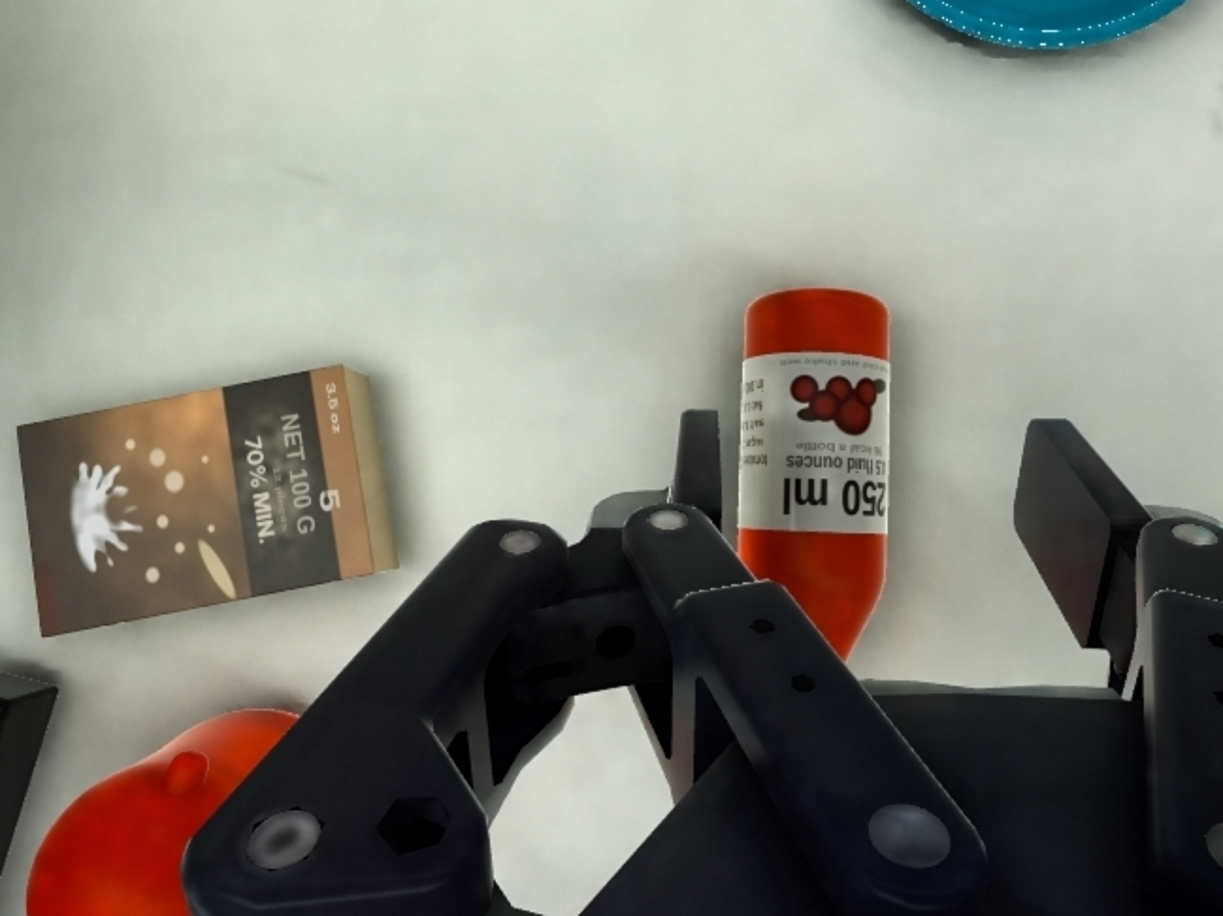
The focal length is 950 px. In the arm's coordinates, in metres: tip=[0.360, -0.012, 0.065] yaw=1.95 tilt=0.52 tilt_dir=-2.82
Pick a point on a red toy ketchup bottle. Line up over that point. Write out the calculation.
Red toy ketchup bottle: pixel (837, 564)
Spot straight below the gripper: (836, 463)
Gap right in the picture ≈ 0.000 m
Gap up in the picture ≈ -0.022 m
Picture right, in the arm's axes = (cos(yaw), sin(yaw)) = (cos(1.95), sin(1.95)) = (-0.370, 0.929)
Picture up, in the arm's axes = (-sin(yaw), cos(yaw)) = (-0.929, -0.370)
Move = gap right · picture right + gap up · picture up = 0.000 · (-0.370, 0.929) + (-0.022) · (-0.929, -0.370) = (0.020, 0.008) m
New position = tip + move = (0.360, -0.012) + (0.020, 0.008) = (0.380, -0.004) m
Length of the move = √(0.020² + 0.008²) = 0.022 m
Lined up before the move (within 0.02 m)? 0.022 ≥ 0.02, so no
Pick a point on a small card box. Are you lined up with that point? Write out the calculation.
Small card box: pixel (193, 496)
Spot straight below the gripper: (836, 463)
Gap right in the picture ≈ -0.141 m
Gap up in the picture ≈ -0.012 m
Picture right, in the arm's axes = (cos(yaw), sin(yaw)) = (cos(1.95), sin(1.95)) = (-0.370, 0.929)
Picture up, in the arm's axes = (-sin(yaw), cos(yaw)) = (-0.929, -0.370)
Move = gap right · picture right + gap up · picture up = -0.141 · (-0.370, 0.929) + (-0.012) · (-0.929, -0.370) = (0.063, -0.127) m
New position = tip + move = (0.360, -0.012) + (0.063, -0.127) = (0.423, -0.139) m
Length of the move = √(0.063² + (-0.127)²) = 0.142 m
Lined up (within 0.02 m)? 0.142 ≥ 0.02, so no
